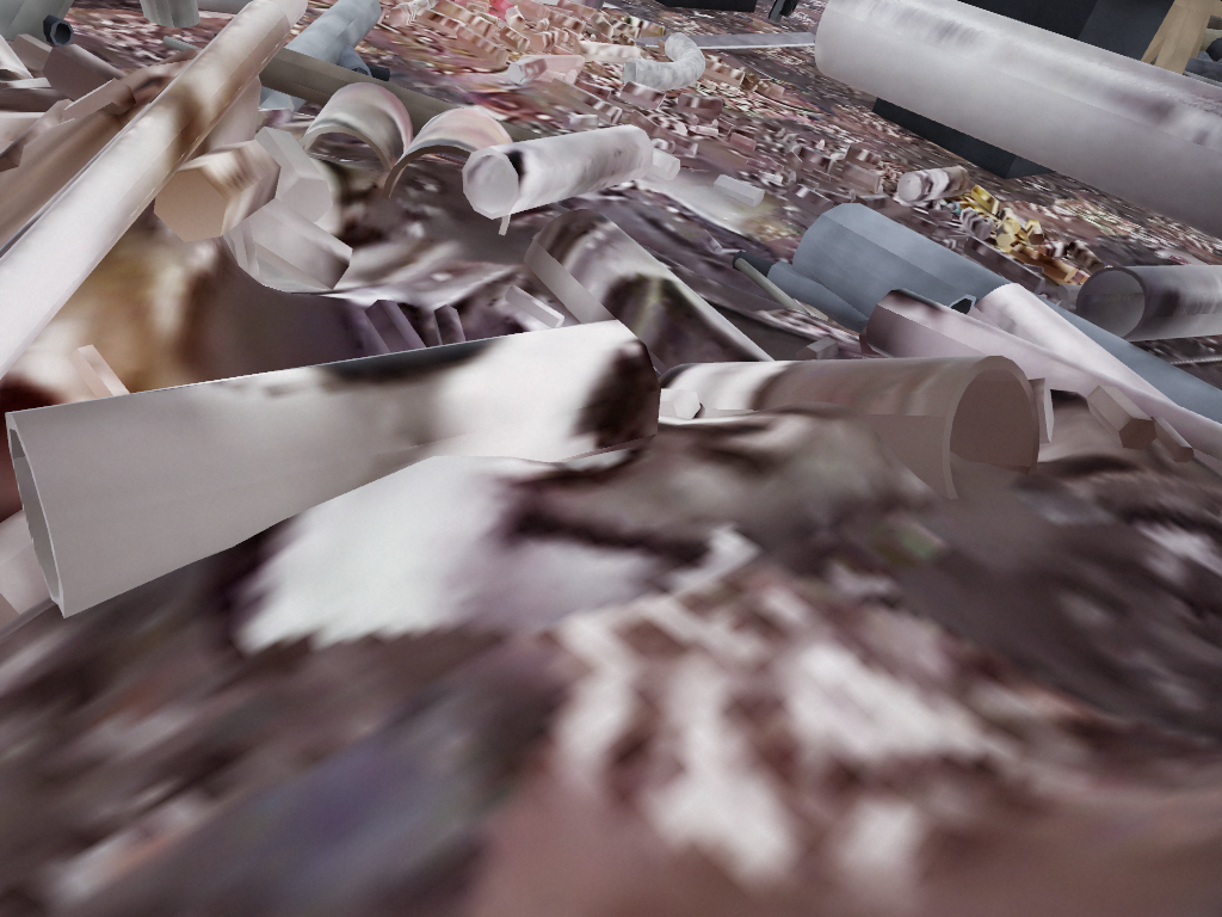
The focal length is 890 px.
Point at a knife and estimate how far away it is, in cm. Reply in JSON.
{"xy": [721, 43], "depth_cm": 83.7}
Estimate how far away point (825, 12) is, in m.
0.50
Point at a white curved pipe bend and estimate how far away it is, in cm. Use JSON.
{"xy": [662, 72], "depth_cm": 68.0}
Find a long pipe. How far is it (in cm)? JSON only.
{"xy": [999, 98], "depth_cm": 44.6}
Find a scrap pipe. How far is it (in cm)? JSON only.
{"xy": [146, 499], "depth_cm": 9.0}
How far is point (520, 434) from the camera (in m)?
0.12
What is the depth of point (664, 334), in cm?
24.9
